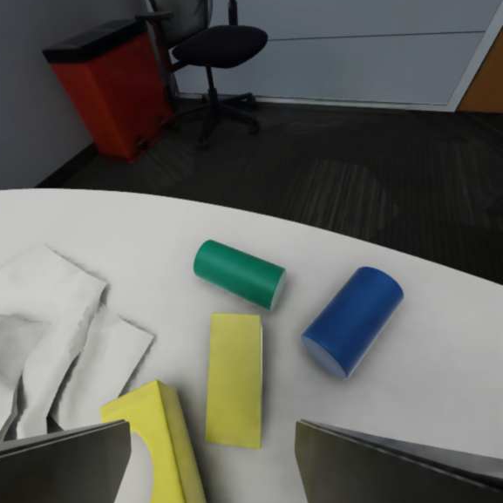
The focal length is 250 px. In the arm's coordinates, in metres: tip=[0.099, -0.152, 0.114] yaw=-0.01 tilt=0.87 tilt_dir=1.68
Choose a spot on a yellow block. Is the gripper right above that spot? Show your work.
Yellow block: pixel (227, 390)
Where the gripper would land: (236, 437)
Error right in the picture: about -0.003 m
Error up in the picture: about 0.019 m
Picture right, in the arm's axes = (cos(yaw), sin(yaw)) = (cos(-0.01), sin(-0.01)) = (1.000, -0.010)
Picture up, in the arm's axes = (-sin(yaw), cos(yaw)) = (0.010, 1.000)
Move = error right * picture right + error up * picture up = -0.003 * (1.000, -0.010) + 0.019 * (0.010, 1.000) = (-0.003, 0.019) m
Goal = tip + move = (0.099, -0.152) + (-0.003, 0.019) = (0.096, -0.133) m
Distance to move = sqrt((-0.003)^2 + 0.019^2) = 0.019 m
Lined up (within 0.02 m)? 0.019 < 0.02, so yes
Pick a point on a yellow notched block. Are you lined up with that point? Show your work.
Yellow notched block: pixel (159, 420)
Where the gripper would land: (236, 437)
Error right in the picture: about -0.032 m
Error up in the picture: about 0.005 m
Picture right, in the arm's axes = (cos(yaw), sin(yaw)) = (cos(-0.01), sin(-0.01)) = (1.000, -0.010)
Picture up, in the arm's axes = (-sin(yaw), cos(yaw)) = (0.010, 1.000)
Move = error right * picture right + error up * picture up = -0.032 * (1.000, -0.010) + 0.005 * (0.010, 1.000) = (-0.032, 0.005) m
Goal = tip + move = (0.099, -0.152) + (-0.032, 0.005) = (0.067, -0.147) m
Distance to move = sqrt((-0.032)^2 + 0.005^2) = 0.032 m
Lined up (within 0.02 m)? 0.032 >= 0.02, so no
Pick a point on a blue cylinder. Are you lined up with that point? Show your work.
Blue cylinder: pixel (365, 320)
Where the gripper would land: (236, 437)
Error right in the picture: about 0.074 m
Error up in the picture: about 0.048 m
Picture right, in the arm's axes = (cos(yaw), sin(yaw)) = (cos(-0.01), sin(-0.01)) = (1.000, -0.010)
Picture up, in the arm's axes = (-sin(yaw), cos(yaw)) = (0.010, 1.000)
Move = error right * picture right + error up * picture up = 0.074 * (1.000, -0.010) + 0.048 * (0.010, 1.000) = (0.074, 0.047) m
Goal = tip + move = (0.099, -0.152) + (0.074, 0.047) = (0.173, -0.105) m
Distance to move = sqrt(0.074^2 + 0.047^2) = 0.088 m
Lined up (within 0.02 m)? 0.088 >= 0.02, so no
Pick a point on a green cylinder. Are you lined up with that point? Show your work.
Green cylinder: pixel (212, 260)
Where the gripper would land: (236, 437)
Error right in the picture: about -0.011 m
Error up in the picture: about 0.093 m
Picture right, in the arm's axes = (cos(yaw), sin(yaw)) = (cos(-0.01), sin(-0.01)) = (1.000, -0.010)
Picture up, in the arm's axes = (-sin(yaw), cos(yaw)) = (0.010, 1.000)
Move = error right * picture right + error up * picture up = -0.011 * (1.000, -0.010) + 0.093 * (0.010, 1.000) = (-0.010, 0.093) m
Goal = tip + move = (0.099, -0.152) + (-0.010, 0.093) = (0.089, -0.059) m
Distance to move = sqrt((-0.010)^2 + 0.093^2) = 0.094 m
Lined up (within 0.02 m)? 0.094 >= 0.02, so no
